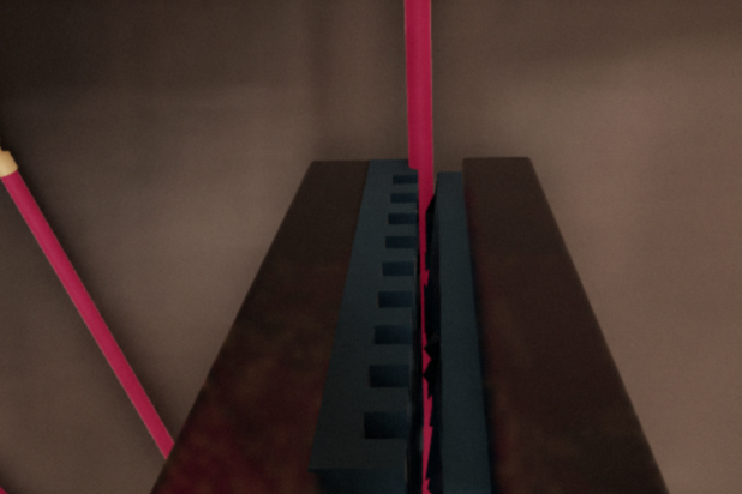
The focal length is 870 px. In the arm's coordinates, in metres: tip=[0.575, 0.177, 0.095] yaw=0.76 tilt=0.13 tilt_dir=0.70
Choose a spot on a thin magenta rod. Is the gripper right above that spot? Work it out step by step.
Thin magenta rod: at (79, 297)
Spot straight below the gripper: (391, 168)
Error right in the picture ≈ -0.039 m
Error up in the picture ≈ -0.013 m
Picture right, in the arm's axes = (cos(yaw), sin(yaw)) = (cos(0.76), sin(0.76)) = (0.725, 0.689)
Picture up, in the arm's axes = (-sin(yaw), cos(yaw)) = (-0.689, 0.725)
Move = error right × picture right + error up × picture up = -0.039 × (0.725, 0.689) + (-0.013) × (-0.689, 0.725) = (-0.019, -0.036) m
Goal = tip + move = (0.575, 0.177) + (-0.019, -0.036) = (0.556, 0.141) m
Distance to move = √((-0.019)² + (-0.036)²) = 0.041 m
Lined up (within 0.02 m)? 0.041 ≥ 0.02, so no
